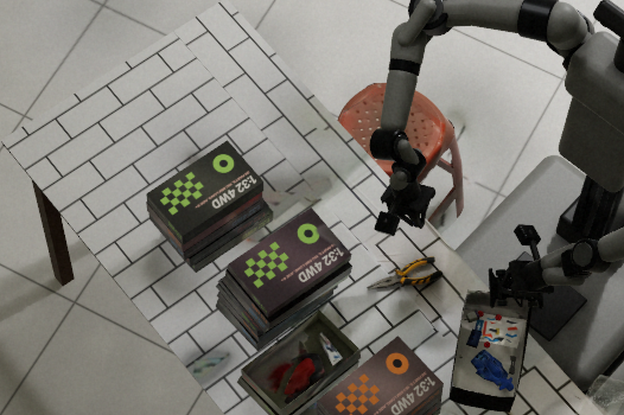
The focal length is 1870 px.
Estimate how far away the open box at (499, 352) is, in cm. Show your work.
Physical size ≈ 14.4 cm
Opposite edges: (456, 345), (524, 357)
Apparent size = √((524 − 456)² + (357 − 345)²) = 69 px
Depth = focal length × physical size / apparent size = 1870 × 14.4 / 69 = 390.3 cm
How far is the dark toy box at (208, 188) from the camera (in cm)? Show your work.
Physical size ≈ 21.7 cm
Opposite edges: (162, 221), (247, 163)
Apparent size = √((247 − 162)² + (221 − 163)²) = 103 px
Depth = focal length × physical size / apparent size = 1870 × 21.7 / 103 = 394.0 cm
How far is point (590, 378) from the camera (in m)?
4.482
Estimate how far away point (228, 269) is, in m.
3.771
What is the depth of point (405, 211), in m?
3.899
